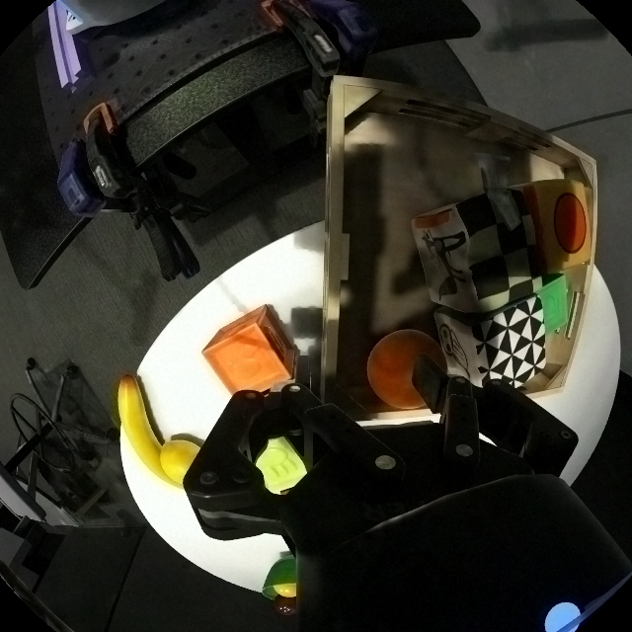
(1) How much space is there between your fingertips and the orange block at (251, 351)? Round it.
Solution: It's 9 cm.
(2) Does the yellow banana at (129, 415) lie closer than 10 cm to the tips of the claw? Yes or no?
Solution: No
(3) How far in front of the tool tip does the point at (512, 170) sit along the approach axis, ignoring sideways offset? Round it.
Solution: Looks like 9 cm.
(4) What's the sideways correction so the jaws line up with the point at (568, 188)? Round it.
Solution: About 18 cm right, I think.
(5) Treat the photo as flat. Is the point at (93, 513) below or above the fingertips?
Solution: The point at (93, 513) appears below the fingertips in the photo.
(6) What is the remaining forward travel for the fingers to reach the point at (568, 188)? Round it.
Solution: Approx. 1 cm.
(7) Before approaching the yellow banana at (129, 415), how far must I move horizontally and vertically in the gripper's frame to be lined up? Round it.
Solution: It's 23 cm left and 10 cm down in the gripper's frame.
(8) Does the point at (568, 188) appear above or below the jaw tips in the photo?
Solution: The point at (568, 188) appears above the jaw tips in the photo.
